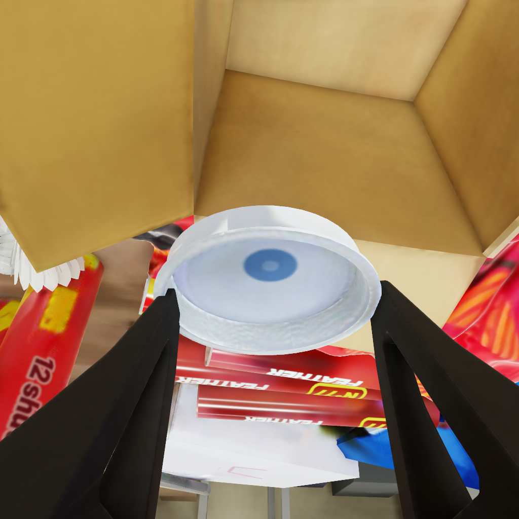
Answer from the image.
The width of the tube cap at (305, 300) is 0.060 m.
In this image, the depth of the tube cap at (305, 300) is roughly 0.136 m.
